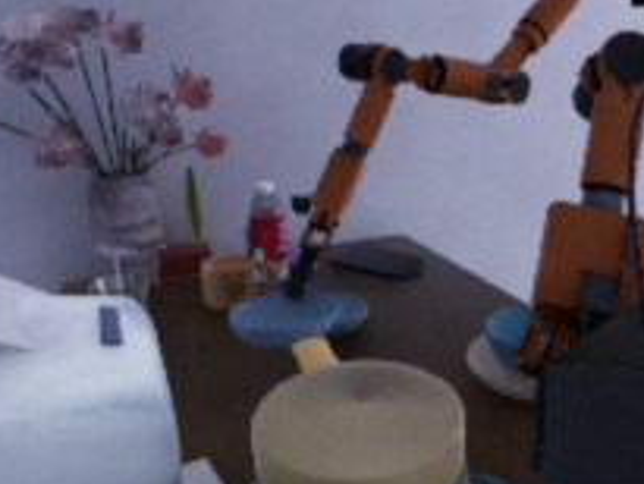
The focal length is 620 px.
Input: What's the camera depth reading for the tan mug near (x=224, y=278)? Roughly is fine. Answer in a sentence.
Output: That's 113 cm.
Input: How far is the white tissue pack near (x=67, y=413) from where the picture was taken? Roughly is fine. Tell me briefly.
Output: Approximately 28 cm.
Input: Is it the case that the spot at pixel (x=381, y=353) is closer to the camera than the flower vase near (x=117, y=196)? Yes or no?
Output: Yes
